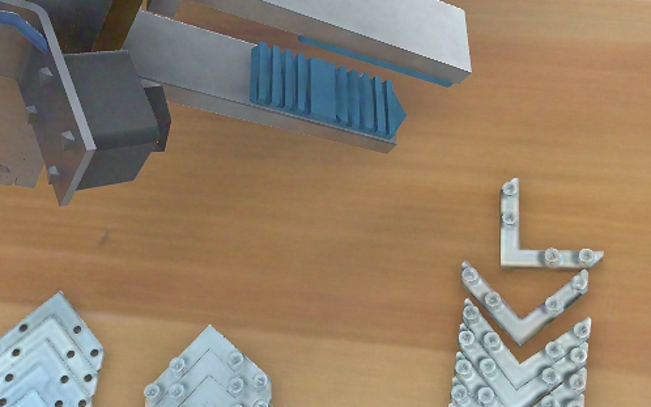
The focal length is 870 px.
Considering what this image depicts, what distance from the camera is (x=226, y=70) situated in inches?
9.75

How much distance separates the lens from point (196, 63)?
0.244m

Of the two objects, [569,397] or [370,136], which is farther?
[569,397]

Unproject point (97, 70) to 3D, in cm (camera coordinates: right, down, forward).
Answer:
(-5.0, -2.9, 19.4)

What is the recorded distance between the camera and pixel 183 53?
244 mm

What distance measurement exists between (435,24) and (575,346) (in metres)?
0.161

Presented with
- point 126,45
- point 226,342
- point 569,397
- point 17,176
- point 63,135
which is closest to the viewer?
point 63,135

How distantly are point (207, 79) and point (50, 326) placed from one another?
7.08 inches

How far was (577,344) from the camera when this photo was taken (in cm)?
33.7

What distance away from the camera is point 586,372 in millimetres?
331

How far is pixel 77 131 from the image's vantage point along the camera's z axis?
7.28 inches

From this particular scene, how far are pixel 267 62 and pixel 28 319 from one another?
0.191m

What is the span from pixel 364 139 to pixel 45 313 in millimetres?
189

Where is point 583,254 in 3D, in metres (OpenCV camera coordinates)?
(0.106, 0.021, 0.350)

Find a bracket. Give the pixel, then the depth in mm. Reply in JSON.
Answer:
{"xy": [510, 225], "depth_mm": 365}

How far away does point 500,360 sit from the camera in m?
0.339

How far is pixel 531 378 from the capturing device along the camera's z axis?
334 millimetres

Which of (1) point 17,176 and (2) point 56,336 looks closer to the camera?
(1) point 17,176
